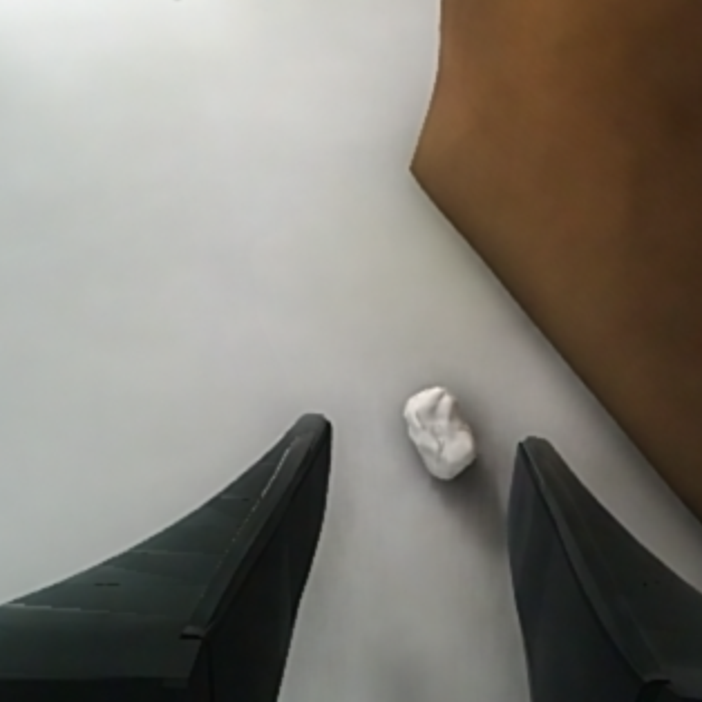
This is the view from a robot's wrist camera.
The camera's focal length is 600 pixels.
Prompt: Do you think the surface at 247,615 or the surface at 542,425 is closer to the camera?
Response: surface at 247,615

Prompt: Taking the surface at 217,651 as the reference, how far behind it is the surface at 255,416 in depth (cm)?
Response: 9.7

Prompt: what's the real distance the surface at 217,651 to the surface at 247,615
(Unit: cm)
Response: 1.2

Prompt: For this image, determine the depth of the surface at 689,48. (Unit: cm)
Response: 8.0

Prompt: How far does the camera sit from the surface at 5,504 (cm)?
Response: 15.4

